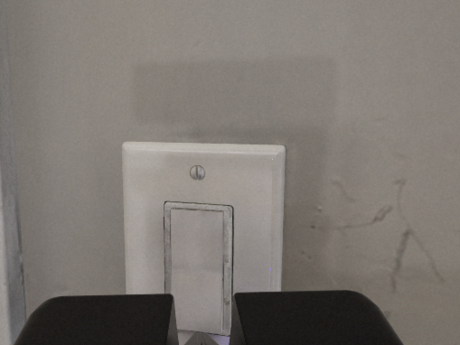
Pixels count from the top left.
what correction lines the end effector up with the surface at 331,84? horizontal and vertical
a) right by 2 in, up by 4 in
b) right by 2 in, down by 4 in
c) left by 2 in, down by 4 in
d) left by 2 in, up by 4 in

a

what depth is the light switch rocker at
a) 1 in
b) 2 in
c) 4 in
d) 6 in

d

